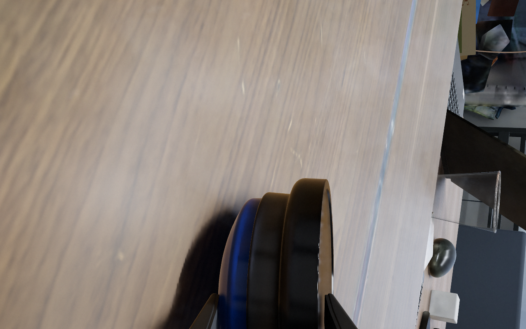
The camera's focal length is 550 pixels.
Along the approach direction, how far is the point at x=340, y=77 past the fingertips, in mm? 164
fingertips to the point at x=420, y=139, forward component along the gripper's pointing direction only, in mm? 411
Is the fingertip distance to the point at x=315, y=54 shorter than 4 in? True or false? False.
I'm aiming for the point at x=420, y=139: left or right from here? right
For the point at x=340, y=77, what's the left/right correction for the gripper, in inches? 1.8 right
